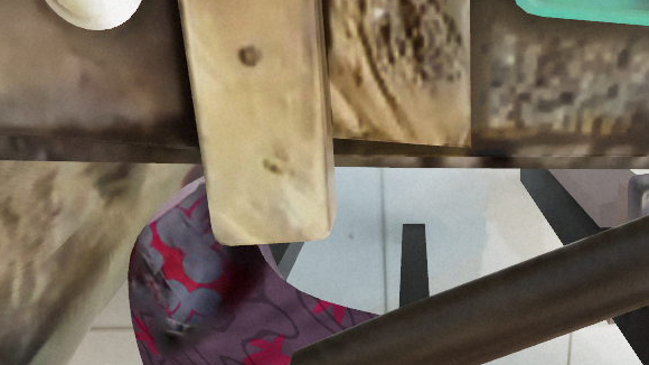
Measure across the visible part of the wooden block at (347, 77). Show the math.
Actual span ≈ 6.3 cm
Endpoints: (189, 79), (469, 77)
Span in the image = √((469 - 189)² + (79 - 77)²) = 280 px
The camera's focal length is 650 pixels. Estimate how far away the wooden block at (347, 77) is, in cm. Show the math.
Depth = focal length · actual span / span in the image = 650 · 6.3 / 280 = 14.6 cm
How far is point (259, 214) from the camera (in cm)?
15.7
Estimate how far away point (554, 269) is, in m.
0.16
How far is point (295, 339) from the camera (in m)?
0.57
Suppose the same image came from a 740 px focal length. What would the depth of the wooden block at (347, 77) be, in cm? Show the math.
Depth = focal length · actual span / span in the image = 740 · 6.3 / 280 = 16.6 cm
